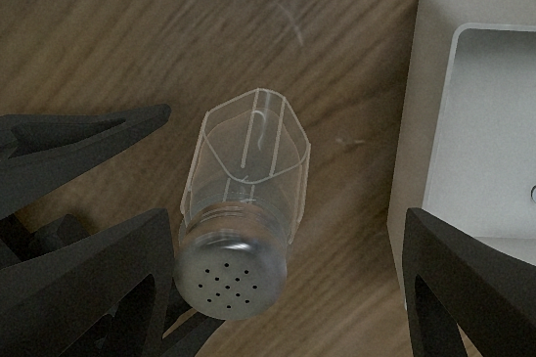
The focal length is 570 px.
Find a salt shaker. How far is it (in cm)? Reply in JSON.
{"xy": [246, 156], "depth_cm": 19.5}
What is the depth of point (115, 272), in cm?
8.8
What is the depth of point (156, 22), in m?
0.23
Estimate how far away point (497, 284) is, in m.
0.07
